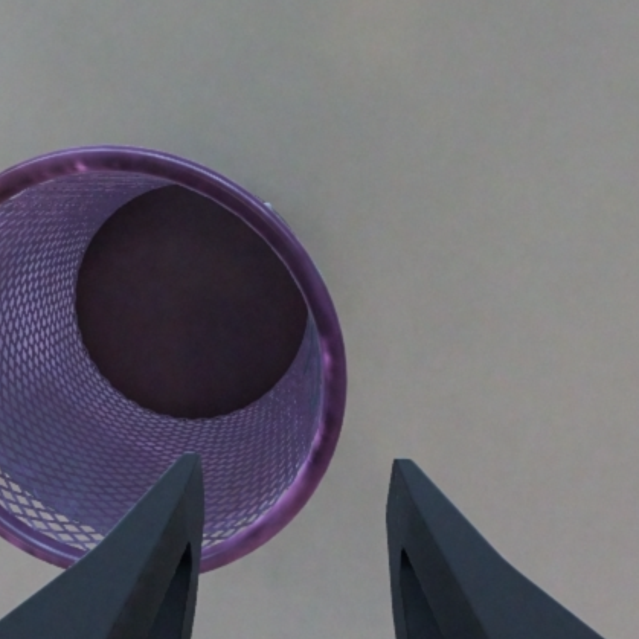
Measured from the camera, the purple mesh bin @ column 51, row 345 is 18.8 centimeters away.
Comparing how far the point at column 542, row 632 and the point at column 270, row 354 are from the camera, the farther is the point at column 270, row 354.
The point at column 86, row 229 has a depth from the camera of 19.2 centimeters.
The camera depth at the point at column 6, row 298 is 15.6 centimeters.
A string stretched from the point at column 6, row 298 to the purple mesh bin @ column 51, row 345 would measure 3.5 centimeters.
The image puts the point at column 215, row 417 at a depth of 22.1 centimeters.
